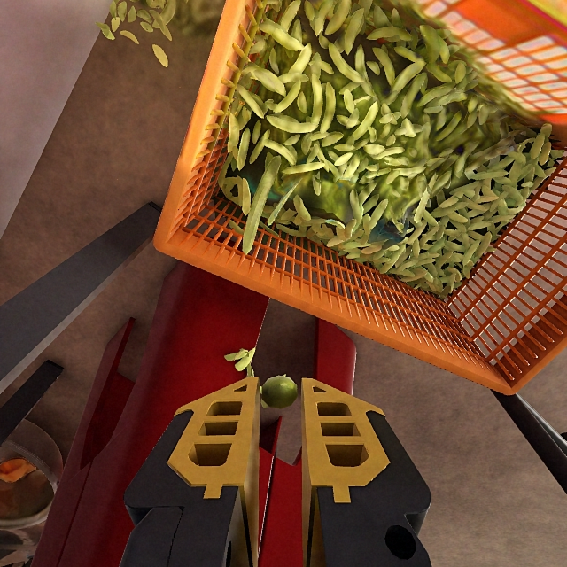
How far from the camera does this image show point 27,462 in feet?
2.929

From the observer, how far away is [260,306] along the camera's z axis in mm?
562

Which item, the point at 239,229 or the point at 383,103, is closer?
the point at 383,103

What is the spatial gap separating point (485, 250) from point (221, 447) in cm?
61.4

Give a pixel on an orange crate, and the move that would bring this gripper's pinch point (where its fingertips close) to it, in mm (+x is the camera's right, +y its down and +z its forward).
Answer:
(195, 164), offset (-89, -166, 203)

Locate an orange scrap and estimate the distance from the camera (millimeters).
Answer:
[15, 466], 886 millimeters

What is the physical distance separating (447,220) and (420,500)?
543mm

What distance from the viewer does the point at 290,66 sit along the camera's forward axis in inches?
16.61

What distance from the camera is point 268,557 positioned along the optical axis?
334 millimetres

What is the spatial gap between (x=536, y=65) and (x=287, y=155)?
277 mm

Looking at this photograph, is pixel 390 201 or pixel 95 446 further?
pixel 95 446

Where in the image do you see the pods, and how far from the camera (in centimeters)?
(350,99), 37.5 centimeters

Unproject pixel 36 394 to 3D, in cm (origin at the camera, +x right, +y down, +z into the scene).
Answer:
(-50.0, 22.5, 68.5)

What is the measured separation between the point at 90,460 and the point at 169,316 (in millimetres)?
304

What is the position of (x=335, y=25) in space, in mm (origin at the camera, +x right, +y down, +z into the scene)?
(54, -268, 351)

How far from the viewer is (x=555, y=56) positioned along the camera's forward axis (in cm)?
32.7

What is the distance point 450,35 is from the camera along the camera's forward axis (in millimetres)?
386

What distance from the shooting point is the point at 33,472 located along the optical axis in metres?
0.936

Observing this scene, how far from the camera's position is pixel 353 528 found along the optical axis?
69 millimetres

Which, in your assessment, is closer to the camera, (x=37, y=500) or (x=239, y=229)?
(x=239, y=229)
